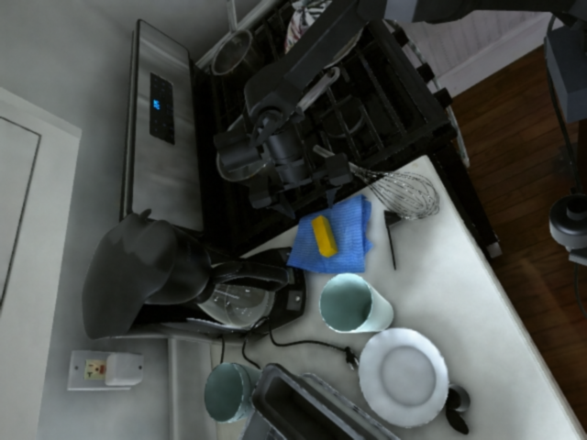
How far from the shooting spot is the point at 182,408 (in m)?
0.71

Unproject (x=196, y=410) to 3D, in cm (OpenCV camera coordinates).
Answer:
(-20.3, 39.9, 73.8)

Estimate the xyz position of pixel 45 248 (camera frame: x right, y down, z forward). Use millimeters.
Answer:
(-227, 26, 322)

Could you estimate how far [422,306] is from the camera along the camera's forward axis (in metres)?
0.58

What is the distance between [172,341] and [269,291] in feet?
0.87

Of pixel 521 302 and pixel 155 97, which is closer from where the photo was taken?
pixel 155 97

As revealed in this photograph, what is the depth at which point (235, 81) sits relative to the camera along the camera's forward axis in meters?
1.03

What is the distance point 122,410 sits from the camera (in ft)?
2.08

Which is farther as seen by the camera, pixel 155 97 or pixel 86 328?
pixel 155 97

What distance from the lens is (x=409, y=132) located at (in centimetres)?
71.7

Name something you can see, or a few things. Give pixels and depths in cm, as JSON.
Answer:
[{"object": "white bowl", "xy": [402, 380], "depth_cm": 55.5}, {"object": "light green cup", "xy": [348, 312], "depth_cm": 60.0}, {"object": "grate", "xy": [424, 102], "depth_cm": 67.8}, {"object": "blue cloth", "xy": [357, 216], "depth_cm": 69.6}, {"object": "yellow block", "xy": [330, 245], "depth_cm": 69.0}]

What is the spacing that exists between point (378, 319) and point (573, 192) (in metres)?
1.09

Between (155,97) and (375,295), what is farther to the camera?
(155,97)

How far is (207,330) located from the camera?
64.7 centimetres

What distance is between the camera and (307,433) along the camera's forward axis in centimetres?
51.2

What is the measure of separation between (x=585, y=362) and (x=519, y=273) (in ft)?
1.07

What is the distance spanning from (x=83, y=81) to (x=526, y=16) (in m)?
1.67

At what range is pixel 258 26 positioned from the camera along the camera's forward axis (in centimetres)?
114.8
